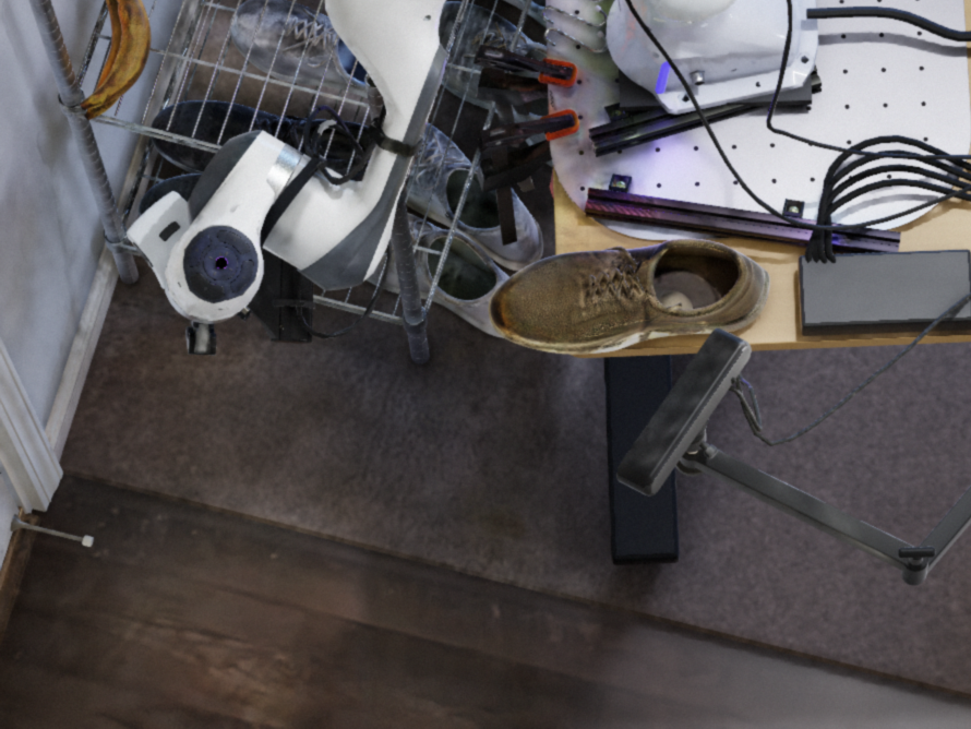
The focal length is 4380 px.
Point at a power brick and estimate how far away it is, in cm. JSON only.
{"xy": [843, 287], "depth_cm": 454.4}
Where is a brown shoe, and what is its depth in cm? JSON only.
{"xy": [524, 311], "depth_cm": 452.4}
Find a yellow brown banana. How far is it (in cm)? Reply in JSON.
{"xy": [136, 44], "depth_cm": 487.3}
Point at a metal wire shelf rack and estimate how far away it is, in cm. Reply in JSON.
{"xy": [106, 196], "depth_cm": 517.7}
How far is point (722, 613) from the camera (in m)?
5.286
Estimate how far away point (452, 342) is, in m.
5.415
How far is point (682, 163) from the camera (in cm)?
462.7
